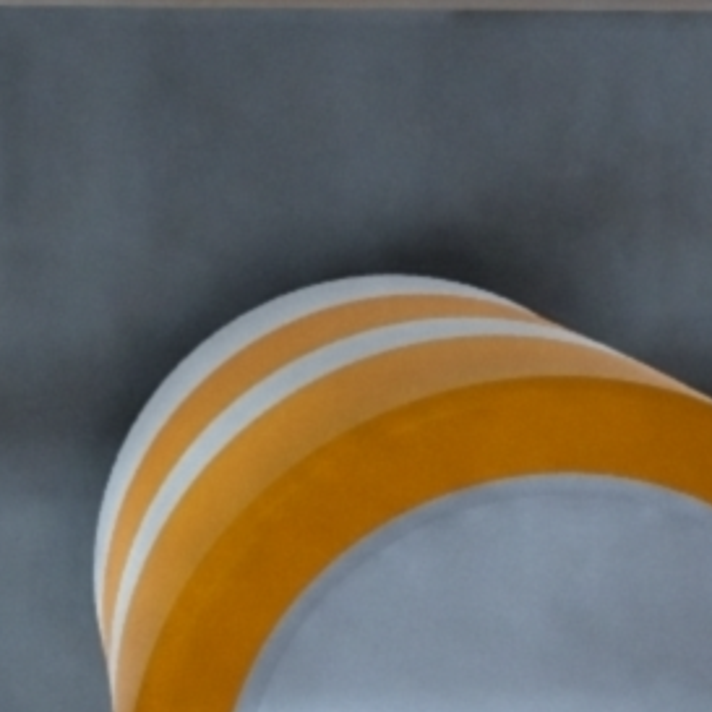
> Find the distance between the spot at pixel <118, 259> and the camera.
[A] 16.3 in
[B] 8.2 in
B
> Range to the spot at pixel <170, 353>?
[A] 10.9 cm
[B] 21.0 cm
B
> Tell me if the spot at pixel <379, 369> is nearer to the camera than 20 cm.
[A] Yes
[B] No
A
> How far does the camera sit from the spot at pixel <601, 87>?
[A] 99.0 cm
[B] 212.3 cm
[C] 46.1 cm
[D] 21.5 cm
D
